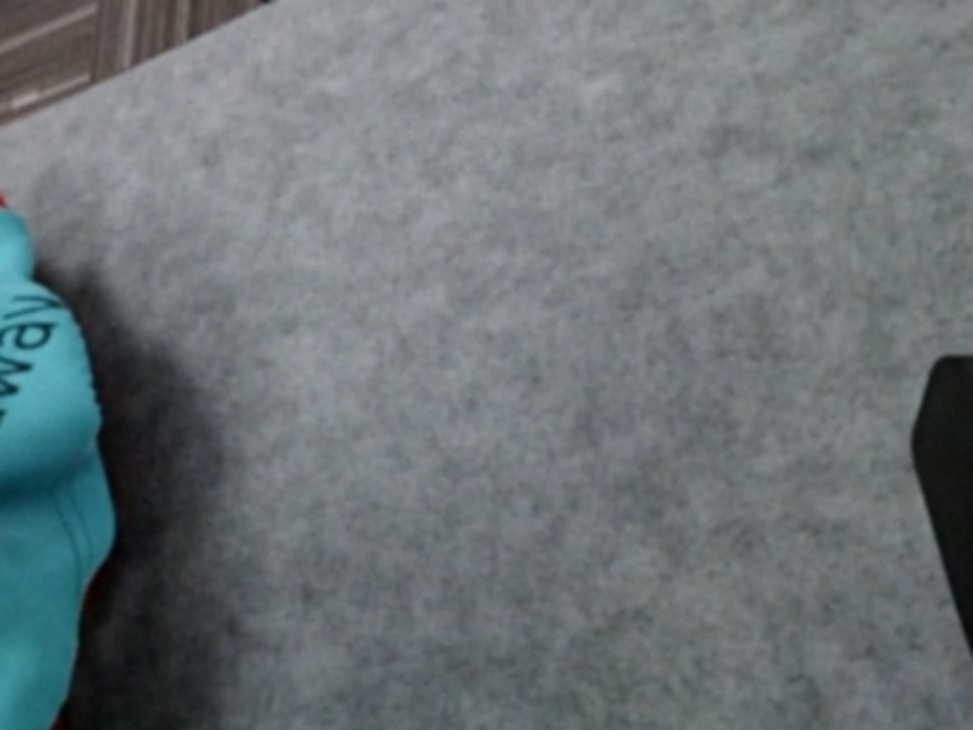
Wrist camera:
remaining end effector advance to the point at (x=190, y=677) (centimeters)? A rough figure will do.
~19 centimetres
Is the point at (x=297, y=718) less than 68 centimetres from where the fingers end? Yes or no?
Yes
What lateral offset separates the point at (x=190, y=677) from the gripper's fingertips (centimeters)? A rough figure will do.
9 centimetres left
